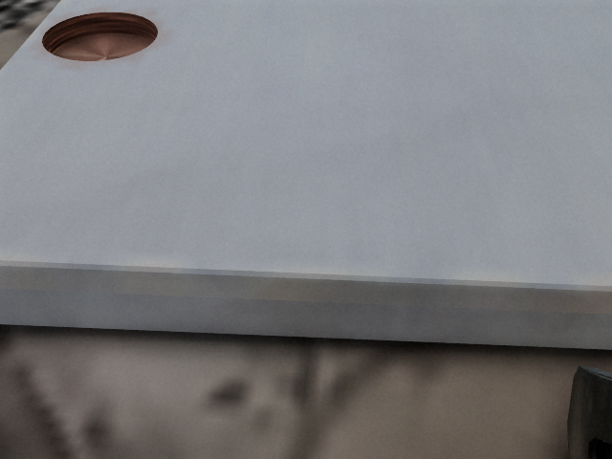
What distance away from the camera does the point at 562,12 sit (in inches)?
7.23

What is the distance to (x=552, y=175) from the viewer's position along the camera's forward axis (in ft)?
0.39

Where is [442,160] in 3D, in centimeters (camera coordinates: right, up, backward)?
(3.0, 1.5, -12.3)

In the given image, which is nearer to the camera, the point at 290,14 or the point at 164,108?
the point at 164,108

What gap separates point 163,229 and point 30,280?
0.03 meters

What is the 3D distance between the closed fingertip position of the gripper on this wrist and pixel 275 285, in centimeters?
2.1

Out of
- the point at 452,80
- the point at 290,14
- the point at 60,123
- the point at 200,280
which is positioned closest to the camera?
the point at 200,280

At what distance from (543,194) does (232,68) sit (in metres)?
0.09

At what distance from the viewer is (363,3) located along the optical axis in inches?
7.24

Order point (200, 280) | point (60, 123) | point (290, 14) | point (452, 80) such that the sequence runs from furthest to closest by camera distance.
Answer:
point (290, 14) > point (452, 80) > point (60, 123) > point (200, 280)

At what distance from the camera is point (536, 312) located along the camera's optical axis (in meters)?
0.10

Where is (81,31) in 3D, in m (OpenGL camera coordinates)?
(-0.069, 0.061, -0.173)

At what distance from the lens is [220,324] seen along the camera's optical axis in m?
0.11

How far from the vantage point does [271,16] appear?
174 mm

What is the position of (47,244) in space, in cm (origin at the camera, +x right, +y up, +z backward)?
(-4.7, -0.3, -10.0)

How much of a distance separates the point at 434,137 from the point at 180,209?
6.1 centimetres

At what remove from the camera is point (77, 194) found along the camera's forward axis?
110 millimetres

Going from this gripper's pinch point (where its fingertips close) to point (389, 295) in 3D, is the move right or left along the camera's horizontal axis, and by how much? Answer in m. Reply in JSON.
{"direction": "right", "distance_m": 0.020}

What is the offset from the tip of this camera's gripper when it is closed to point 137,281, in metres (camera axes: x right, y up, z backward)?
(-0.025, 0.019, -0.009)

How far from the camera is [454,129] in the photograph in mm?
132

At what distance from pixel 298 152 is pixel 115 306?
0.164ft

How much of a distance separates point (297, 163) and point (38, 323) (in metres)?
0.06

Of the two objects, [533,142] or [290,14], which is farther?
[290,14]

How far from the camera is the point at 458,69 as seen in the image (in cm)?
15.3

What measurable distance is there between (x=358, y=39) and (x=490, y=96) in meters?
0.04

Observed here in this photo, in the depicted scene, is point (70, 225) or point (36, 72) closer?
point (70, 225)
